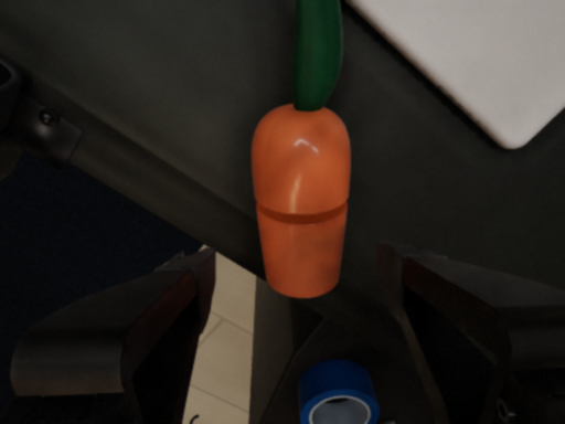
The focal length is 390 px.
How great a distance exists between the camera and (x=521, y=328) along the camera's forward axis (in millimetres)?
69

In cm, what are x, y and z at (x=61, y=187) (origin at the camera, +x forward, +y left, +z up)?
(98.4, 56.0, 6.3)

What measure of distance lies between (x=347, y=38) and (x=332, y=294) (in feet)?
0.419

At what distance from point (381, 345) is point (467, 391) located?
0.135m

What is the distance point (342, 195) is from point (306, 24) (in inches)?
2.42

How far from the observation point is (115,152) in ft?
0.567

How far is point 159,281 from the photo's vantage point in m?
0.103

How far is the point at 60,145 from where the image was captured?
16.9 centimetres

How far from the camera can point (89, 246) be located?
3.497ft

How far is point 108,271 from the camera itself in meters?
1.104

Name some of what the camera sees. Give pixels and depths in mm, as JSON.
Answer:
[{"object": "orange carrot", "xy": [287, 191], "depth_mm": 142}, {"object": "tape roll", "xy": [360, 387], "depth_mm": 483}]

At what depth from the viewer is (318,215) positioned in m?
0.153

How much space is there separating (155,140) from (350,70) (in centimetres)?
8.9

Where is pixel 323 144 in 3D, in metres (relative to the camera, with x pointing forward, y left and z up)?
(0.136, -0.014, 0.024)

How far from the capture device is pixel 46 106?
163 millimetres

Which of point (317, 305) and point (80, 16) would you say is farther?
point (317, 305)
